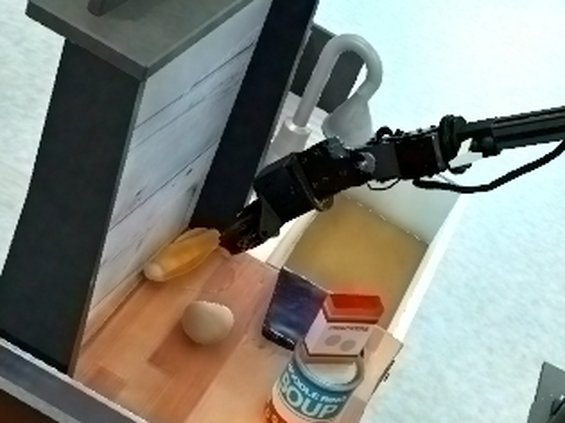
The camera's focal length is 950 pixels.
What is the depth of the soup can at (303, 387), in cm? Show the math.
Real span ~ 6.3 cm
Opposite edges: (279, 374), (343, 408)
Span in pixels = sqrt((343 - 279)**2 + (408 - 374)**2) = 72 px
Distance from the camera = focal length * real span / span in pixels = 950 * 6.3 / 72 = 83.1 cm
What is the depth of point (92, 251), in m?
0.591
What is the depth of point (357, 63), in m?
1.224
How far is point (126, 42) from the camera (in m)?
0.512
